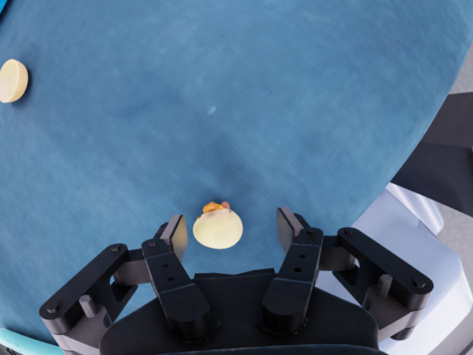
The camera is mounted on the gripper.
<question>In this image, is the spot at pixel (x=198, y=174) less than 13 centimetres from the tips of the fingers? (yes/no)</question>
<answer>yes</answer>
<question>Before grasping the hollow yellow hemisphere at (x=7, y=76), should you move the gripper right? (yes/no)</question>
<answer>no</answer>
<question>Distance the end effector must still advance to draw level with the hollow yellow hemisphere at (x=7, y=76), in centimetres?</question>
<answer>4 centimetres</answer>
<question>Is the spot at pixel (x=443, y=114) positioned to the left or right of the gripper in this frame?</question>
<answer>right</answer>
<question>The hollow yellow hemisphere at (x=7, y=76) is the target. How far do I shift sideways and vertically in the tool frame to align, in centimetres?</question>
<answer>25 centimetres to the left and 13 centimetres up</answer>
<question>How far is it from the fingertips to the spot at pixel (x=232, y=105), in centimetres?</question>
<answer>9 centimetres</answer>
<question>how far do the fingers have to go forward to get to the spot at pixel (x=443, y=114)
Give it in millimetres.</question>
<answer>124 millimetres</answer>
